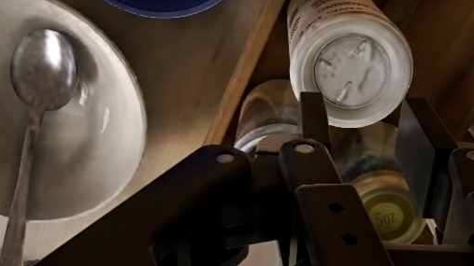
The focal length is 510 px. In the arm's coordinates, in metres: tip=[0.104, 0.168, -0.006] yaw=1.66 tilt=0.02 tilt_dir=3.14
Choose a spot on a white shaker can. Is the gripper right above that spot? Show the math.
White shaker can: at (373, 84)
Where the gripper would land: (342, 77)
Offset right in the picture ≈ 0.013 m
Offset up in the picture ≈ -0.002 m
Picture right, in the arm's axes = (cos(yaw), sin(yaw)) = (cos(1.66), sin(1.66)) = (-0.089, 0.996)
Picture up, in the arm's axes = (-sin(yaw), cos(yaw)) = (-0.996, -0.089)
Move = offset right · picture right + offset up · picture up = 0.013 · (-0.089, 0.996) + (-0.002) · (-0.996, -0.089) = (0.001, 0.013) m
Target = tip + move = (0.104, 0.168) + (0.001, 0.013) = (0.105, 0.181) m
Distance to move = √(0.001² + 0.013²) = 0.013 m
Lined up (within 0.02 m)? 0.013 < 0.02, so yes
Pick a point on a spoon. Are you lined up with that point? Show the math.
Spoon: at (35, 57)
Where the gripper would land: (342, 77)
Offset right in the picture ≈ -0.172 m
Offset up in the picture ≈ -0.032 m (measured in the arm's xy plane; from this camera angle, the point appears above the landing spot)
Picture right, in the arm's axes = (cos(yaw), sin(yaw)) = (cos(1.66), sin(1.66)) = (-0.089, 0.996)
Picture up, in the arm's axes = (-sin(yaw), cos(yaw)) = (-0.996, -0.089)
Move = offset right · picture right + offset up · picture up = -0.172 · (-0.089, 0.996) + (-0.032) · (-0.996, -0.089) = (0.047, -0.168) m
Target = tip + move = (0.104, 0.168) + (0.047, -0.168) = (0.151, 0.000) m
Distance to move = √(0.047² + (-0.168)²) = 0.174 m
Lined up (within 0.02 m)? 0.174 ≥ 0.02, so no
